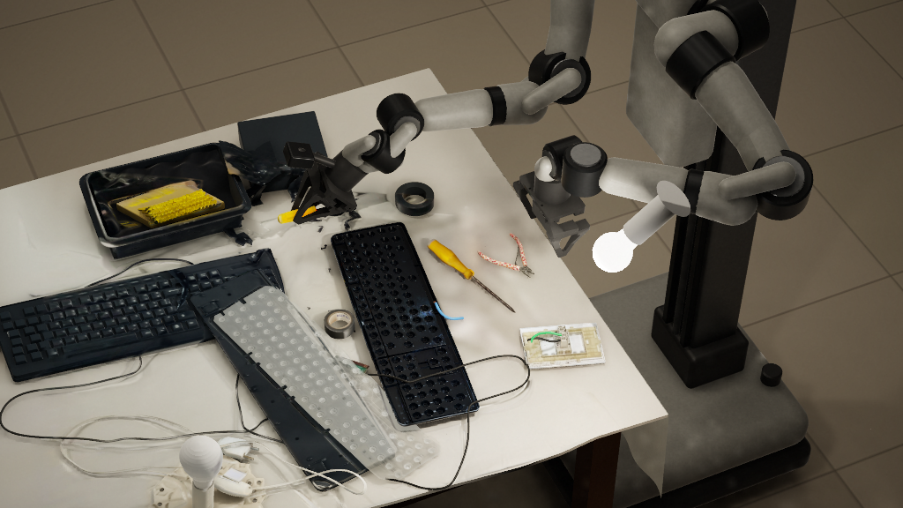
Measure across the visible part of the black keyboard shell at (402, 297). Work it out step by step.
True size ≈ 13.8 cm
Edges: (356, 316), (431, 286)
Apparent size = √((431 − 356)² + (316 − 286)²) = 81 px
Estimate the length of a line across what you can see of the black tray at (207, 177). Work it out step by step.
True size ≈ 25.6 cm
Edges: (91, 218), (241, 181)
Apparent size = √((241 − 91)² + (218 − 181)²) = 154 px
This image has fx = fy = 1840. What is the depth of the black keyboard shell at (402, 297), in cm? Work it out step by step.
Distance = focal length × true size / apparent size = 1840 × 13.8 / 81 = 313.5 cm
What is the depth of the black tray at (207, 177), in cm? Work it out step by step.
Distance = focal length × true size / apparent size = 1840 × 25.6 / 154 = 305.9 cm
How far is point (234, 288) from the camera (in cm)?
297.6
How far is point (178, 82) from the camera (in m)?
4.510
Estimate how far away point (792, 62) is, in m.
4.587
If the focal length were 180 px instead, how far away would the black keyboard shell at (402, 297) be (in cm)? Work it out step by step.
Distance = focal length × true size / apparent size = 180 × 13.8 / 81 = 30.7 cm
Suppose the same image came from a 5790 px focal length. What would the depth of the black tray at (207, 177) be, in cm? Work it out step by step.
Distance = focal length × true size / apparent size = 5790 × 25.6 / 154 = 962.5 cm
